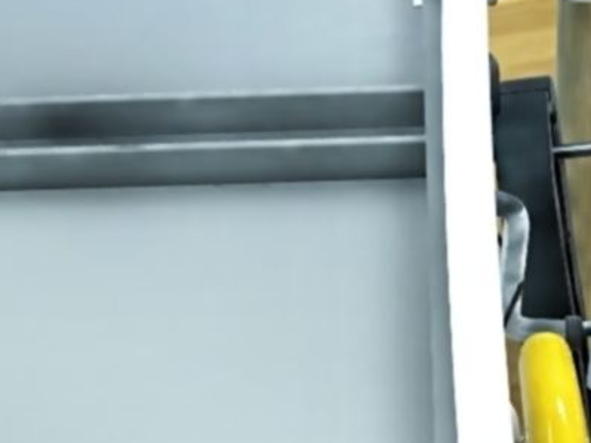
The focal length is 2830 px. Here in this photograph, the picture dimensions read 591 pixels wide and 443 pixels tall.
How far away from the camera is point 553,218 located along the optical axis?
818mm

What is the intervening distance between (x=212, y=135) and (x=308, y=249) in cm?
5.3

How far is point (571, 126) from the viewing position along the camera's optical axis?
93.6 cm

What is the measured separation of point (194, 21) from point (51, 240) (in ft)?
0.32

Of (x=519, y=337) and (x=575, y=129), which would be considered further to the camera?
(x=575, y=129)

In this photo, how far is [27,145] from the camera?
0.72m

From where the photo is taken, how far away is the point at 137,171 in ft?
2.29

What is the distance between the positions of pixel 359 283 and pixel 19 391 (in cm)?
8.5

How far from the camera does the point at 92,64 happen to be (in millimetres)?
744

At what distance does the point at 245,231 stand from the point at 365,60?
0.250 feet

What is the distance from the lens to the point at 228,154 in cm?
69.5

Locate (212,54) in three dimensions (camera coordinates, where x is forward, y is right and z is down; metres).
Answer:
(0.745, -0.022, -0.044)

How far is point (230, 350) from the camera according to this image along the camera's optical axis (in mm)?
652

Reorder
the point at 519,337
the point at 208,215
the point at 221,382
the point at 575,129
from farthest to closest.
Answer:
the point at 575,129, the point at 519,337, the point at 208,215, the point at 221,382

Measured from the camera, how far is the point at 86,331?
660mm

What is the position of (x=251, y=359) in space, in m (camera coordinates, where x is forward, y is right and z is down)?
(0.649, -0.010, 0.032)

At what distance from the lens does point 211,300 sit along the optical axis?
2.186 feet

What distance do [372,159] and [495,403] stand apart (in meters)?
0.11

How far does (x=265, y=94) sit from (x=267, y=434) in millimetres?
113

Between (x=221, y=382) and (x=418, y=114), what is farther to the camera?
(x=418, y=114)

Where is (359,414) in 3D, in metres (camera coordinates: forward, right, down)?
(0.633, 0.014, 0.043)

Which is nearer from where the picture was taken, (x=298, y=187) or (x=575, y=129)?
(x=298, y=187)

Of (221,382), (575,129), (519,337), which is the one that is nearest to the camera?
(221,382)
